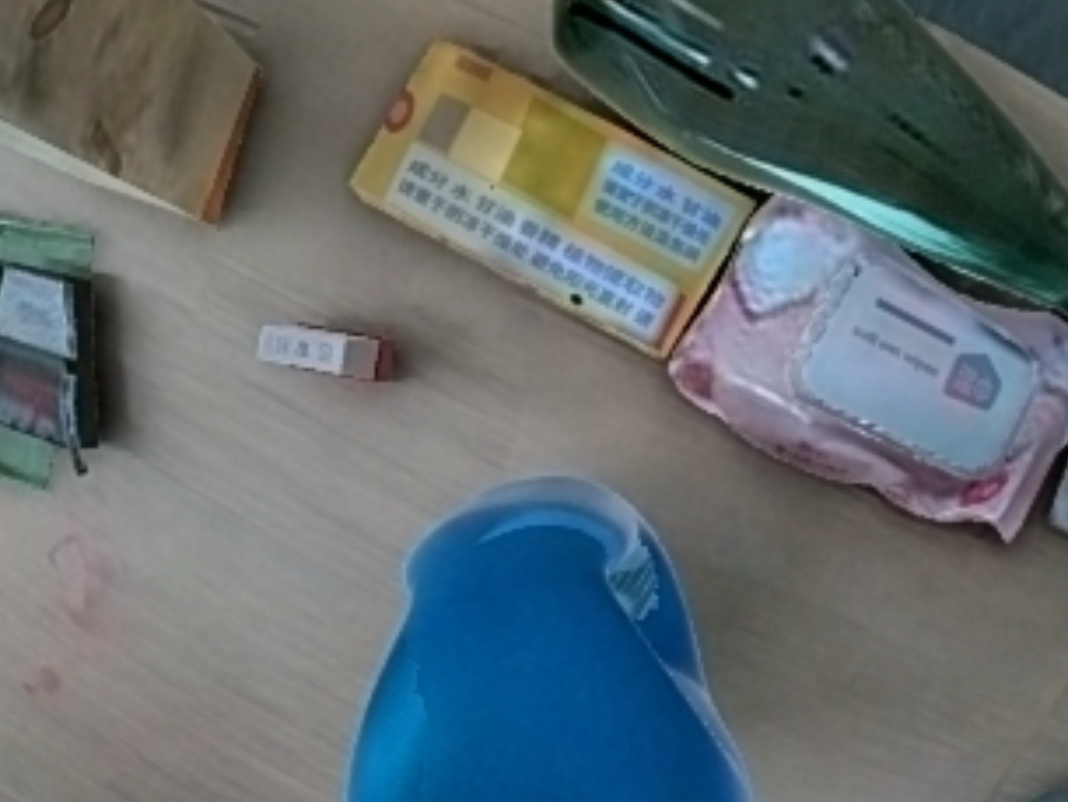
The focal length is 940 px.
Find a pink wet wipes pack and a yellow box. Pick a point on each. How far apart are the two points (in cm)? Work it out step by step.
Pink wet wipes pack: pixel (817, 288), depth ≈ 35.8 cm
Yellow box: pixel (646, 239), depth ≈ 36.6 cm
Gap across the image ≈ 6.9 cm
Depth gap = 36.6 − 35.8 = 0.8 cm
Total distance = √(gap across the image² + depth gap²) = √(6.9² + 0.8²) = 6.9 cm
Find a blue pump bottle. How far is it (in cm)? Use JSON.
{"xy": [569, 600], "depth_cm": 14.7}
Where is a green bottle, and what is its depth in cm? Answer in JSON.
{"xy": [677, 36], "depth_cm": 29.8}
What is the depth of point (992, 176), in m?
0.319
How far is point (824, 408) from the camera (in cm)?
34.8
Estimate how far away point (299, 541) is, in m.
0.384
